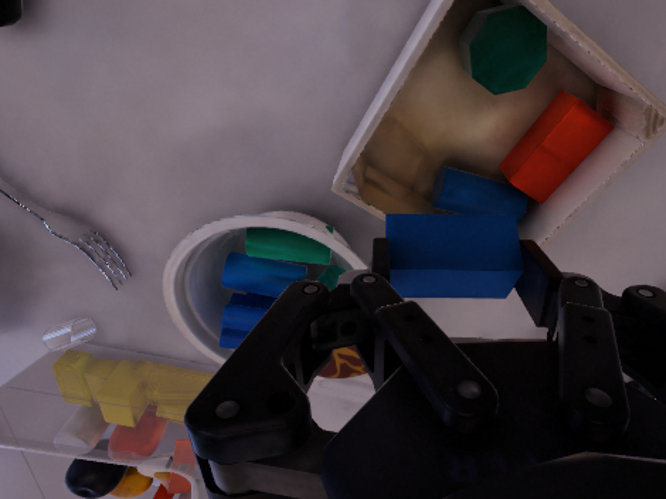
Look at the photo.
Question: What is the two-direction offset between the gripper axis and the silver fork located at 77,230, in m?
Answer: left by 0.266, down by 0.036

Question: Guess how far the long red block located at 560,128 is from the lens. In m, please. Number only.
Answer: 0.224

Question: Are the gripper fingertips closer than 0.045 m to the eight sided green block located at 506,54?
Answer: no

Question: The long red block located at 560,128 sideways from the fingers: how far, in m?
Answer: right by 0.075

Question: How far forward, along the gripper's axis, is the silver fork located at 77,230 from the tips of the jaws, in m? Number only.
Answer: 0.117

